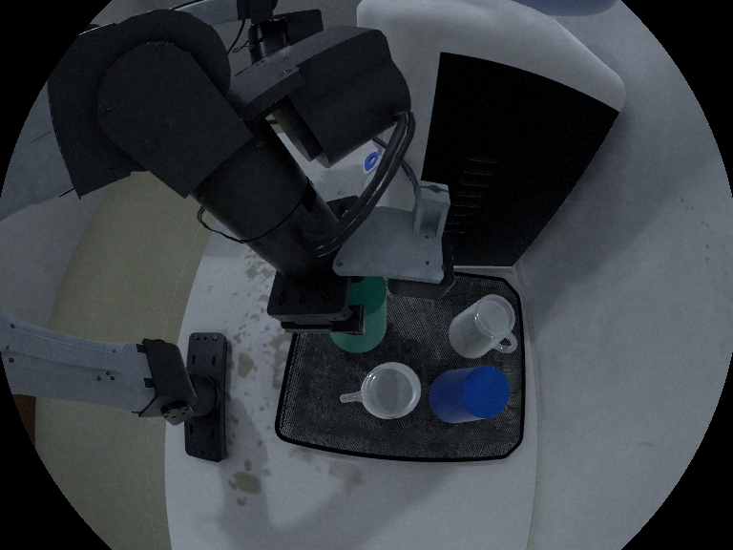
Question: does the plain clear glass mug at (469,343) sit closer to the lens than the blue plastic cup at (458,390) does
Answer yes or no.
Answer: No.

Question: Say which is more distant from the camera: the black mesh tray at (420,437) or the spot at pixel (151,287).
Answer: The spot at pixel (151,287).

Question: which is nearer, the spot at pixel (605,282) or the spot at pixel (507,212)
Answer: The spot at pixel (605,282).

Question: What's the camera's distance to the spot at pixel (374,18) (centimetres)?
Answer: 14 centimeters.

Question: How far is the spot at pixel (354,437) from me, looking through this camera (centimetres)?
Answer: 29 centimeters.

